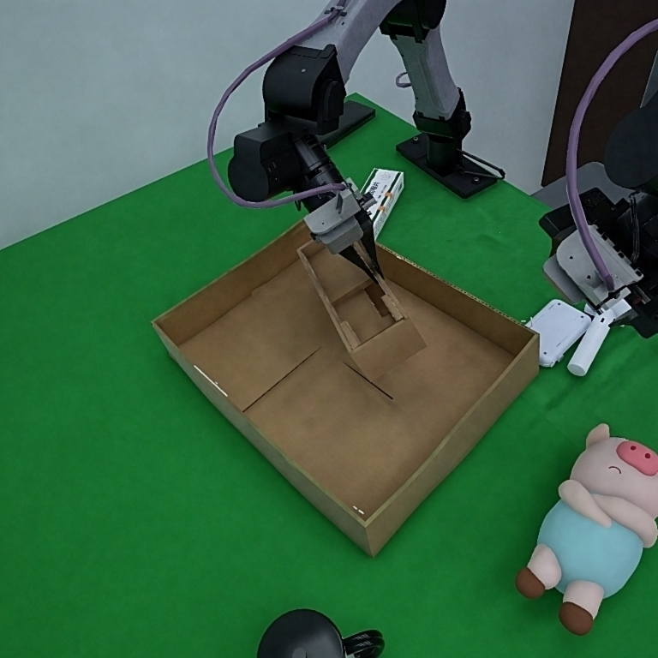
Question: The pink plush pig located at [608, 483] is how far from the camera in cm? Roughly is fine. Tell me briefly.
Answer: About 60 cm from the camera.

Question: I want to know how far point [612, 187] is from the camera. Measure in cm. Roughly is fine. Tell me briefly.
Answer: I'd say 138 cm.

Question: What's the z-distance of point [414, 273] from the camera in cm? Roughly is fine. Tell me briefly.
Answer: Its depth is about 87 cm.

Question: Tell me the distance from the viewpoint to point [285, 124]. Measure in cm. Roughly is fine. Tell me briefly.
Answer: Somewhere near 65 cm.

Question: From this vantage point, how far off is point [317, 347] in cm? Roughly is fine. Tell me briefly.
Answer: Point [317, 347] sits about 86 cm away.

